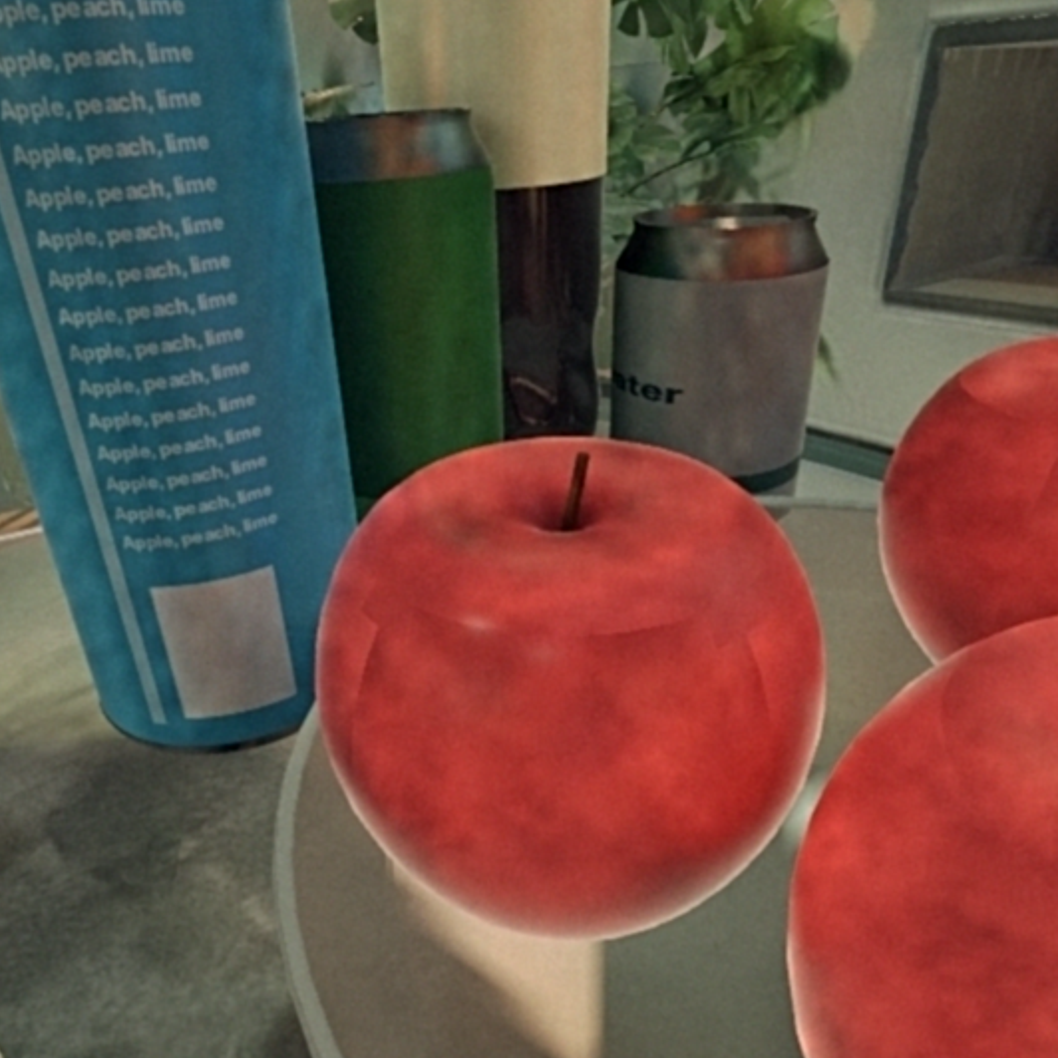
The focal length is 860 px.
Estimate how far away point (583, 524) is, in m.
0.123
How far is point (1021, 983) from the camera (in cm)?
6.3
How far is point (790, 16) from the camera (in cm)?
104.7
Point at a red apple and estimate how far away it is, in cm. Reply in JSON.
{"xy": [629, 653], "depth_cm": 9.7}
